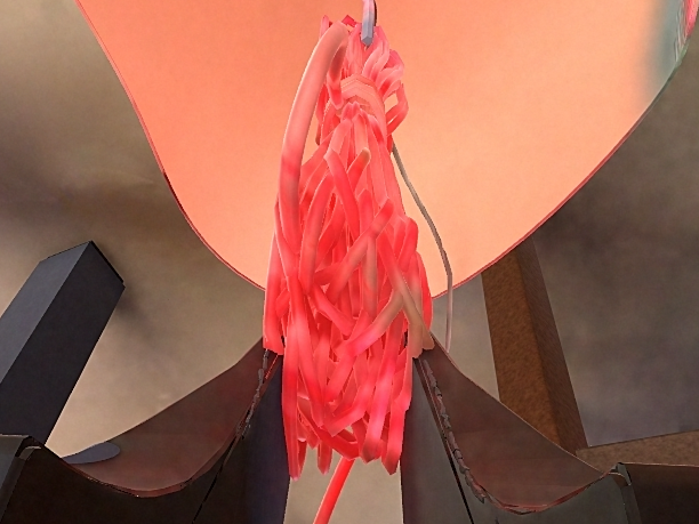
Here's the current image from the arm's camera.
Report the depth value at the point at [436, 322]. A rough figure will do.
65 centimeters
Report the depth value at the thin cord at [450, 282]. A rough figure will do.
24 centimeters
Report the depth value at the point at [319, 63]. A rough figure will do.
10 centimeters
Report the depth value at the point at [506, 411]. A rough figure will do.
9 centimeters
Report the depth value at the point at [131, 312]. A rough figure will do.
66 centimeters
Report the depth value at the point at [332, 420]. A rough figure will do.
12 centimeters
